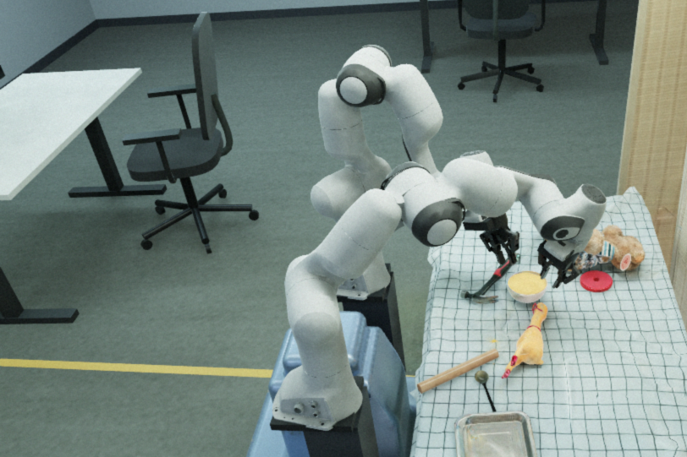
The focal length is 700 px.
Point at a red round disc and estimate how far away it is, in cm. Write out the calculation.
Position in the image: (589, 282)
Edge pixels: (579, 281), (612, 281)
Apparent size = 612 - 579 = 33 px
True size ≈ 9.5 cm
Distance = focal length · true size / apparent size = 700 · 9.5 / 33 = 201.5 cm
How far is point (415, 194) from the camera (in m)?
1.447
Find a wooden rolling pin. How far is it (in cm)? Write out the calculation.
Position in the image: (459, 367)
Edge pixels: (417, 389), (498, 351)
Apparent size = √((498 - 417)² + (389 - 351)²) = 89 px
True size ≈ 24.2 cm
Distance = focal length · true size / apparent size = 700 · 24.2 / 89 = 190.3 cm
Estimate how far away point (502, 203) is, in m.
1.531
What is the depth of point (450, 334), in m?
1.953
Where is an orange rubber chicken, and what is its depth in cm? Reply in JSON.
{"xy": [534, 344], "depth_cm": 180.6}
